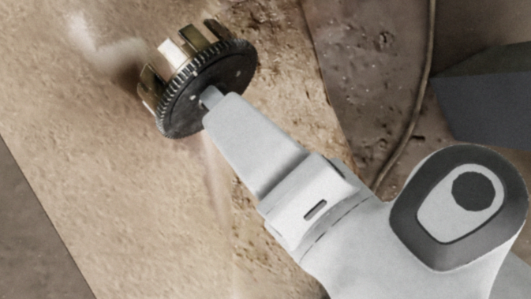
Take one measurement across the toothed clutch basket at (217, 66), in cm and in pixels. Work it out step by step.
Actual size ≈ 10.2 cm
Edges: (152, 113), (236, 37)
Apparent size = sqrt((236 - 152)^2 + (113 - 37)^2) = 113 px
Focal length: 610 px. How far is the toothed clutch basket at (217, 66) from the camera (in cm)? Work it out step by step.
Depth = focal length * actual size / apparent size = 610 * 10.2 / 113 = 55.1 cm
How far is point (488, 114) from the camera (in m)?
1.07
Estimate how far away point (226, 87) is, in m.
0.57
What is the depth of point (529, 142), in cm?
99.2
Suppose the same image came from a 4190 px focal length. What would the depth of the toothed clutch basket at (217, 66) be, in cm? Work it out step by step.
Depth = focal length * actual size / apparent size = 4190 * 10.2 / 113 = 378.2 cm
